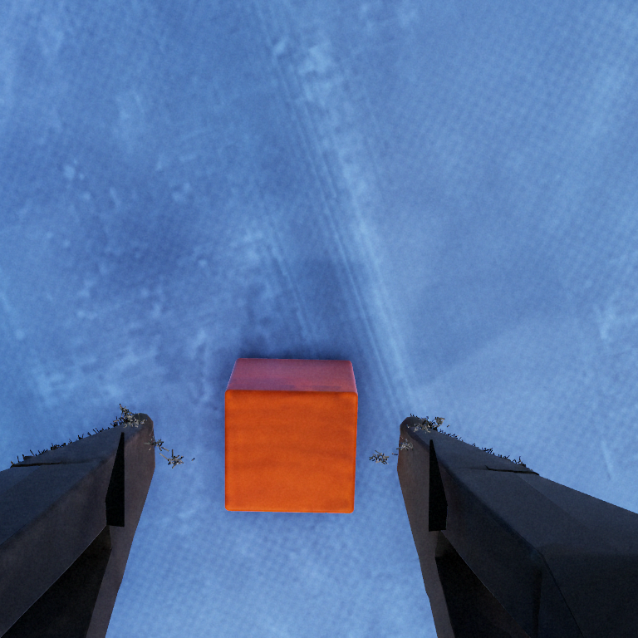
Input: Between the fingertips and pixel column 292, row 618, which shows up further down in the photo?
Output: Pixel column 292, row 618.
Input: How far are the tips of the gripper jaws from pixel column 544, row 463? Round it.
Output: About 6 centimetres.
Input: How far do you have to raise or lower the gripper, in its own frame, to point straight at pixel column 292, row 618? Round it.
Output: 5 centimetres down.
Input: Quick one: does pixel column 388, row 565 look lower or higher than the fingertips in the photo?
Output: Lower.
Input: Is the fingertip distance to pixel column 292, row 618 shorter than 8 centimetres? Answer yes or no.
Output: Yes.
